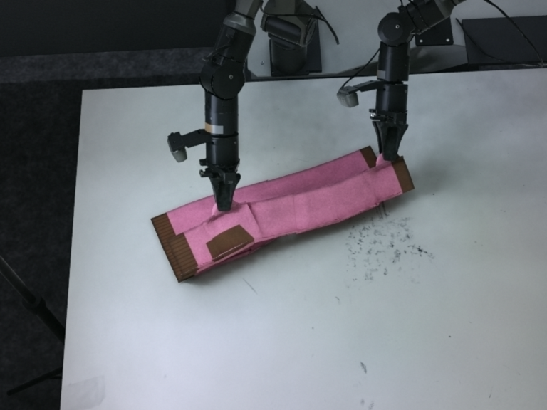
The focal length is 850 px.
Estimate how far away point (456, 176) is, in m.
1.656
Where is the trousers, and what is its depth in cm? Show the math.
Location: (330, 201)
Endpoints: (163, 250), (403, 159)
Size in the image = √((403 − 163)² + (250 − 159)²) = 257 px
Real size ≈ 47.2 cm
Distance = focal length × real size / size in the image = 850 × 47.2 / 257 = 156.1 cm
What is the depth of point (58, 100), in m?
2.647
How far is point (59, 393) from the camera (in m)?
2.253
